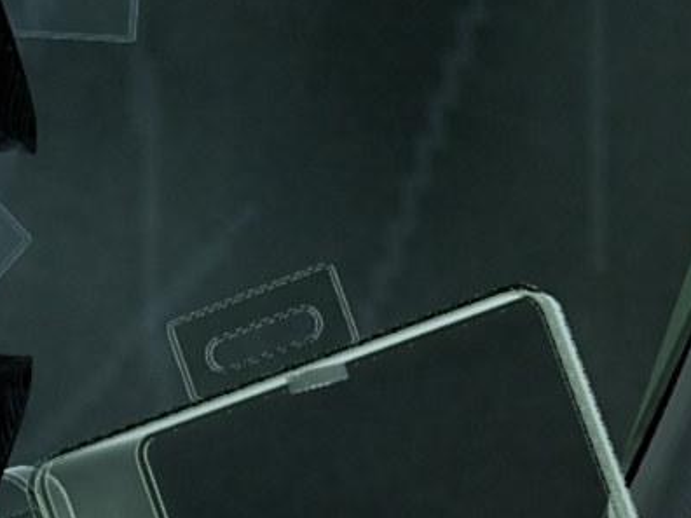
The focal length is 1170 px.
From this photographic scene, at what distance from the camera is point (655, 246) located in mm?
263

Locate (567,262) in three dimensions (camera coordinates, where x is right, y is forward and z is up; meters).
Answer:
(0.052, 0.268, -0.001)

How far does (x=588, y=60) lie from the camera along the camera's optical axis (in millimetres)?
267

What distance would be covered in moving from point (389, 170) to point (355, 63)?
27mm

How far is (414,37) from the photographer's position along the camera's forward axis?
0.278m

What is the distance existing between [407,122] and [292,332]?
0.190 ft

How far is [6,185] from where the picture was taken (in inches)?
12.05

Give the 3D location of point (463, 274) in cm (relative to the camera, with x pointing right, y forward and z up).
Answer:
(2.8, 27.5, -0.4)

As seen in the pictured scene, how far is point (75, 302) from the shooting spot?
301 millimetres

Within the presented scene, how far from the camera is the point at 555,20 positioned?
269 millimetres

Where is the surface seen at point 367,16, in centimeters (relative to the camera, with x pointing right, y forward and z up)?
(0.6, 28.1, 5.8)

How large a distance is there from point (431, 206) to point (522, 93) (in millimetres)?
34

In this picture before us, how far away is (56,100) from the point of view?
0.992 ft

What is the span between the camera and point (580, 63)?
0.267m

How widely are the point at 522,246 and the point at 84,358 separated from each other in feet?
0.374

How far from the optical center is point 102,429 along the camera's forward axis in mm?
299

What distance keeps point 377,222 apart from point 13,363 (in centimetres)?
11.1

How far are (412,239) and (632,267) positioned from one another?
52 mm
